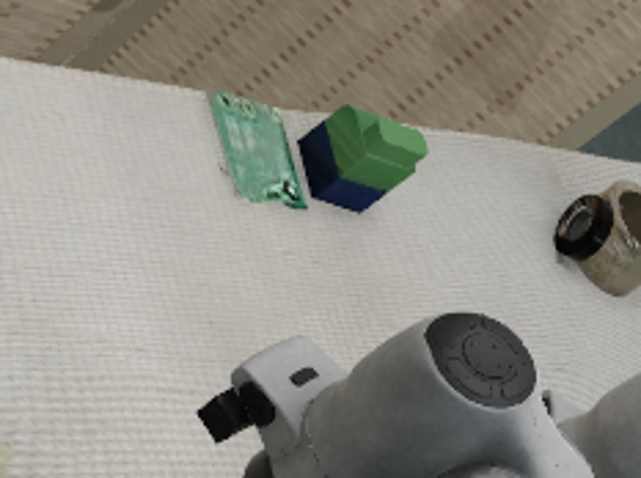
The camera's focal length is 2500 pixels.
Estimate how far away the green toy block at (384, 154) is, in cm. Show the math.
Real size ≈ 8.0 cm
Edges: (330, 136), (415, 164)
Size in pixels = sqrt((415 - 330)^2 + (164 - 136)^2) = 89 px
Depth = focal length * real size / size in pixels = 2500 * 8.0 / 89 = 224.7 cm
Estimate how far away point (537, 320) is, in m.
2.397
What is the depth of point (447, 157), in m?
2.440
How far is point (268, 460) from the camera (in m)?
1.607
